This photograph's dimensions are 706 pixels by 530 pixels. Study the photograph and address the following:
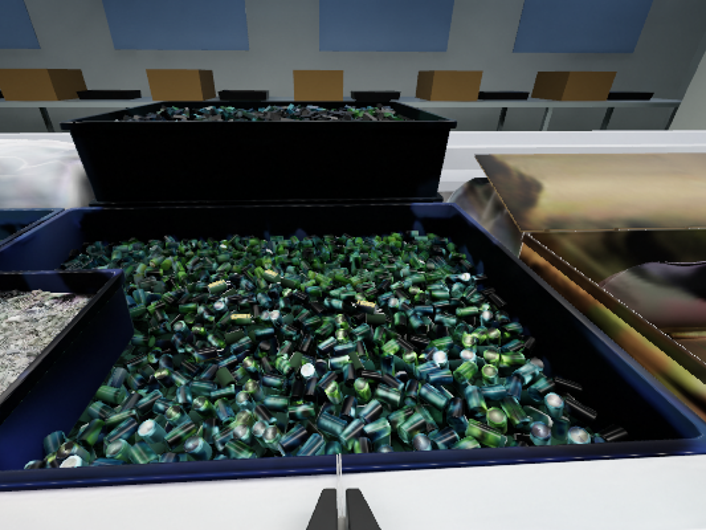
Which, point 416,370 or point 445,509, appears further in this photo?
point 416,370

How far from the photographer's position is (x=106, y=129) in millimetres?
296

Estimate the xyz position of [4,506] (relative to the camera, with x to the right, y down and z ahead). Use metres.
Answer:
(-0.108, 0.075, 0.096)

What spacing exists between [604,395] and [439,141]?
256 millimetres

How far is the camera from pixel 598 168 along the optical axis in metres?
0.391

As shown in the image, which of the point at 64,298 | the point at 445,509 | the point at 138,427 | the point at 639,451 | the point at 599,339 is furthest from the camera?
the point at 64,298

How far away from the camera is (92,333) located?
0.186 meters

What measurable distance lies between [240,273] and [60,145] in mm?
324

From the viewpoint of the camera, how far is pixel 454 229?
1.170ft

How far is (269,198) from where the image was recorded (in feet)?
1.163

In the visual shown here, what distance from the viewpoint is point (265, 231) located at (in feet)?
1.156

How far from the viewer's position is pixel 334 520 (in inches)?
3.34

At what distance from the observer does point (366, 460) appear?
12.1cm

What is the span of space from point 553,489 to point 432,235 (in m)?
0.274

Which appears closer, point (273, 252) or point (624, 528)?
point (624, 528)

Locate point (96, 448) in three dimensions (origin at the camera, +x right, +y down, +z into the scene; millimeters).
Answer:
(-134, 95, 164)

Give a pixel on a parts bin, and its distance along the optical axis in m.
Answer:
(134, 172), 0.323 m

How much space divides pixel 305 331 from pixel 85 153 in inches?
11.23
